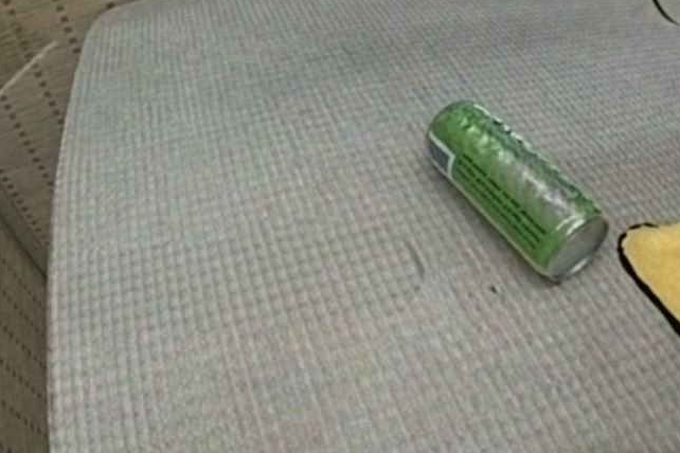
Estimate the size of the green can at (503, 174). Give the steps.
Real span ≈ 14.7 cm
Edges: (440, 111), (589, 260)
Span in pixels = √((589 − 440)² + (260 − 111)²) = 211 px
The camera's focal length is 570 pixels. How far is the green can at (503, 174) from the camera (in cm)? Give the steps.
Distance = focal length × real span ÷ span in pixels = 570 × 14.7 ÷ 211 = 39.7 cm
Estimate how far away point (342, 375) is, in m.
0.321
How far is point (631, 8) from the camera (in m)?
0.657
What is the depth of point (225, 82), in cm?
51.4
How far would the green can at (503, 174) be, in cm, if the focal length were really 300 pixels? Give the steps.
Distance = focal length × real span ÷ span in pixels = 300 × 14.7 ÷ 211 = 20.9 cm
